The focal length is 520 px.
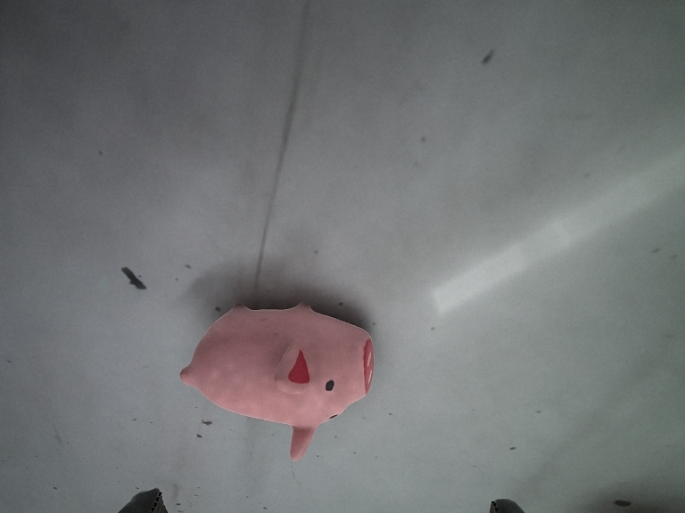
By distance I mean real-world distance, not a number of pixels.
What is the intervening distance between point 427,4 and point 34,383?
0.187 meters

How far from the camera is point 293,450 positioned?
0.128m

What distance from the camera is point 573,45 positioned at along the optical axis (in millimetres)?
89

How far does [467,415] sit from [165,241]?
0.097m

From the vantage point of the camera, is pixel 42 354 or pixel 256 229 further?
pixel 42 354

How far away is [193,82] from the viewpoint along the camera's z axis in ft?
0.356

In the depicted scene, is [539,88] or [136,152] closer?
[539,88]

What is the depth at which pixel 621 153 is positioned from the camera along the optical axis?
0.098m

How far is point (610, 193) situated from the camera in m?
0.103

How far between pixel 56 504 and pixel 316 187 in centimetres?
23.3

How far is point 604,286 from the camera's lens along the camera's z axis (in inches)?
4.53

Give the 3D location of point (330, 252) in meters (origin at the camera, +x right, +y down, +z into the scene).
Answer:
(-0.003, -0.001, 0.126)

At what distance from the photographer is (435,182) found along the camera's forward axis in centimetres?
10.9

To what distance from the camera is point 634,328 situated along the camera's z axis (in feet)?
0.393

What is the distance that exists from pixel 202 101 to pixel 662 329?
114 mm

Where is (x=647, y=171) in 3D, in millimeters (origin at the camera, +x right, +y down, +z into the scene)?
(58, -16, 99)

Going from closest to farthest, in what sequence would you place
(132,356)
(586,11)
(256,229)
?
(586,11)
(256,229)
(132,356)
